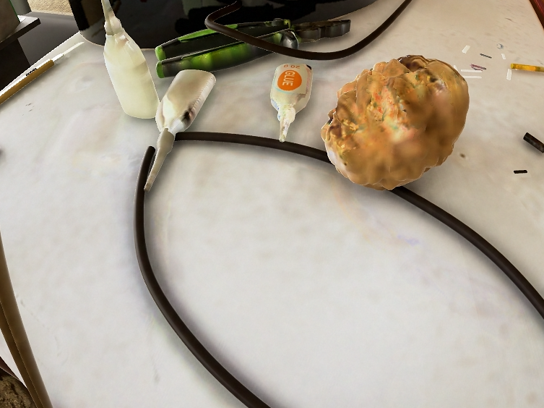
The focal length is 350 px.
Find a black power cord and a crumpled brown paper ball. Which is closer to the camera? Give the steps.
Black power cord: at (368, 40), depth ~ 29.9 cm
Crumpled brown paper ball: at (361, 141), depth ~ 16.7 cm
Compare the depths: 16.7 < 29.9
Closer to the camera: crumpled brown paper ball
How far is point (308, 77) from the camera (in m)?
0.250
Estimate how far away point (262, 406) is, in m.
0.114
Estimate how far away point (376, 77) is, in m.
0.165
